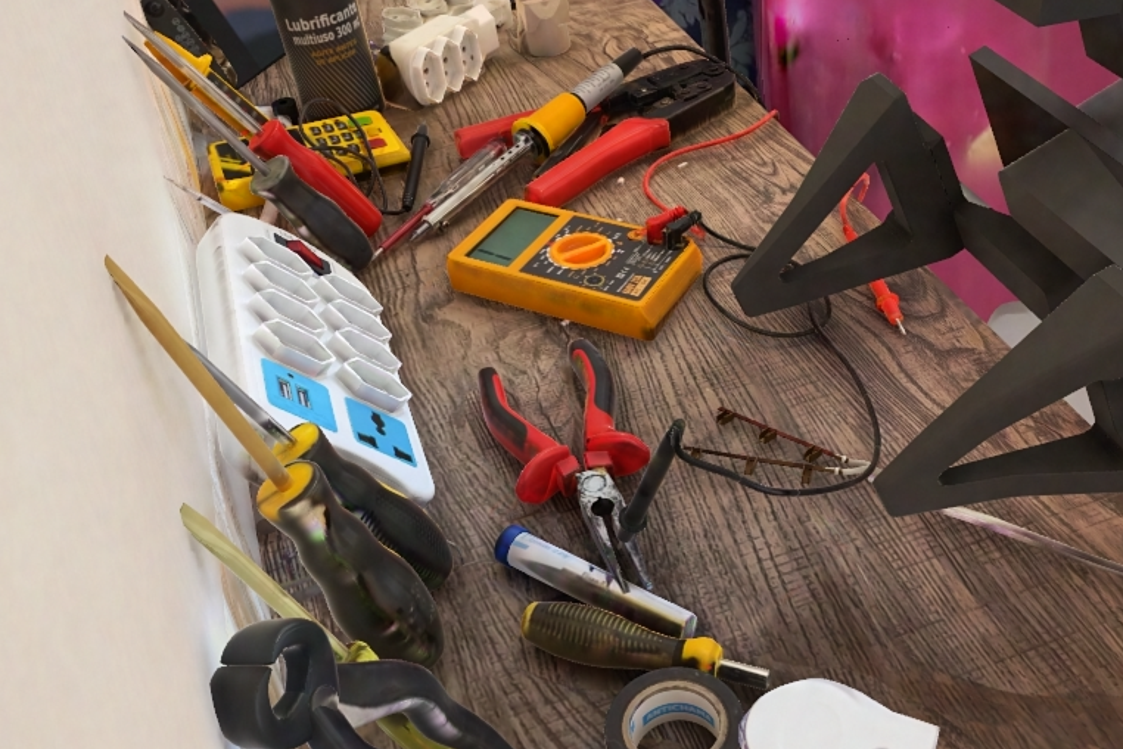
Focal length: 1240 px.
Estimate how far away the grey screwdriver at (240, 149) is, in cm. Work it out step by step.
Physical size ≈ 16.2 cm
Edges: (144, 63), (368, 263)
Size in the image = √((368 − 144)² + (263 − 63)²) = 300 px
Distance = focal length × physical size ÷ size in the image = 1240 × 16.2 ÷ 300 = 67.0 cm
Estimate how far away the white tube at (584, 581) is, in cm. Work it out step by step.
Physical size ≈ 8.6 cm
Edges: (510, 545), (694, 634)
Size in the image = √((694 − 510)² + (634 − 545)²) = 204 px
Distance = focal length × physical size ÷ size in the image = 1240 × 8.6 ÷ 204 = 52.3 cm
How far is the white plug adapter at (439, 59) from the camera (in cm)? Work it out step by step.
Physical size ≈ 5.3 cm
Edges: (423, 25), (455, 92)
Size in the image = √((455 − 423)² + (92 − 25)²) = 74 px
Distance = focal length × physical size ÷ size in the image = 1240 × 5.3 ÷ 74 = 88.8 cm
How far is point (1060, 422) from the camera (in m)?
0.56
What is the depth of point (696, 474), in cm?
55.7
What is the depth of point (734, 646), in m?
0.48
